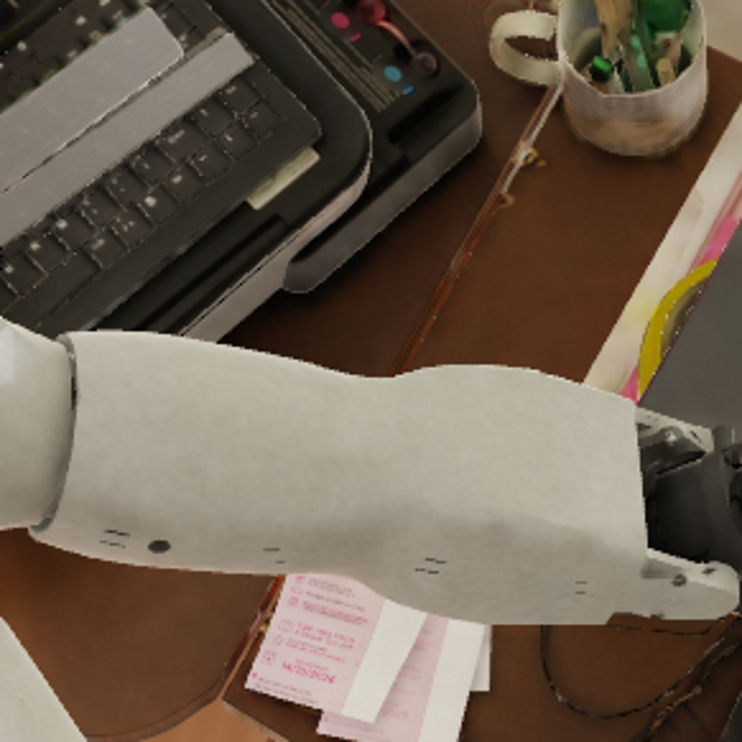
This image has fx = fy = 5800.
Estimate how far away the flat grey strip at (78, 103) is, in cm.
327.4
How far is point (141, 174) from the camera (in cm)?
308.4
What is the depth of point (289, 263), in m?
3.150
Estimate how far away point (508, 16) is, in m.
3.177
